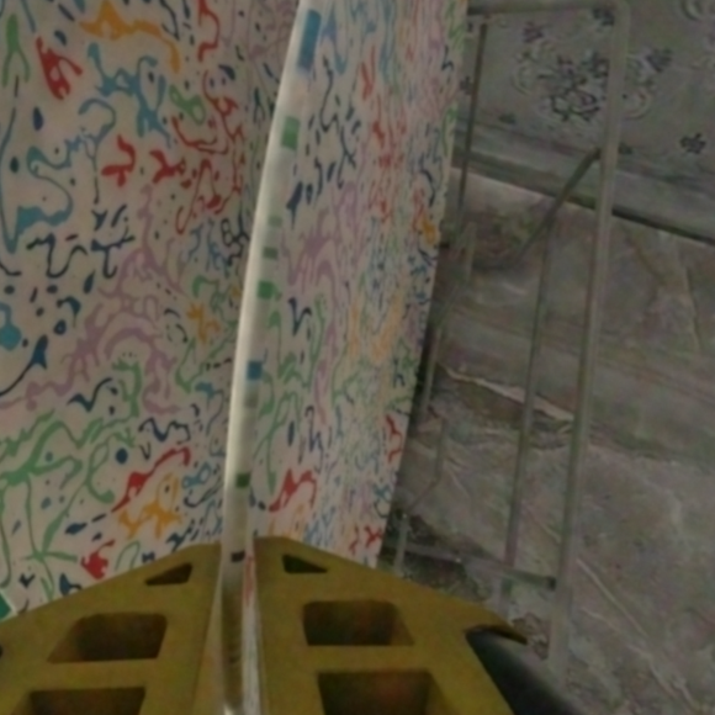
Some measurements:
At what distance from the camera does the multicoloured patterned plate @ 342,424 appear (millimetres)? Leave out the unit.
177

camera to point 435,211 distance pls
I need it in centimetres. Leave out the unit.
29.2

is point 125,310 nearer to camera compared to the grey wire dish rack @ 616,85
yes

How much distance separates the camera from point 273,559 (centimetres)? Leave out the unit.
7.8

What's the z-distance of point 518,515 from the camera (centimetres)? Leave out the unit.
24.5

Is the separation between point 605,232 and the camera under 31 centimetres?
yes

